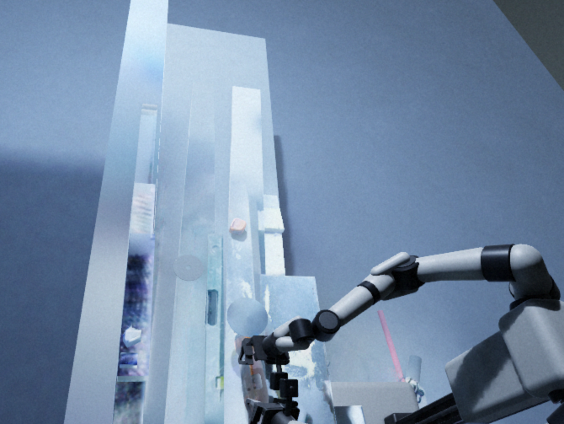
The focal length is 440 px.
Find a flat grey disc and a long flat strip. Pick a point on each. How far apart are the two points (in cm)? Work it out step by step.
Flat grey disc: pixel (183, 274), depth ≈ 138.5 cm
Long flat strip: pixel (141, 263), depth ≈ 91.3 cm
Gap across the image ≈ 6.9 cm
Depth gap = 138.5 - 91.3 = 47.2 cm
Total distance = sqrt(gap across the image^2 + depth gap^2) = sqrt(6.9^2 + 47.2^2) = 47.7 cm
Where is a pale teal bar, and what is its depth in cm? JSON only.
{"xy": [213, 339], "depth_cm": 125.9}
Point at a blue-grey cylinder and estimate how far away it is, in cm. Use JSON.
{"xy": [412, 365], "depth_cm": 215.5}
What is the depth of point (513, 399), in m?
1.06
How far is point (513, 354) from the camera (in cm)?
102.4
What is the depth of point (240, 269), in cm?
144.1
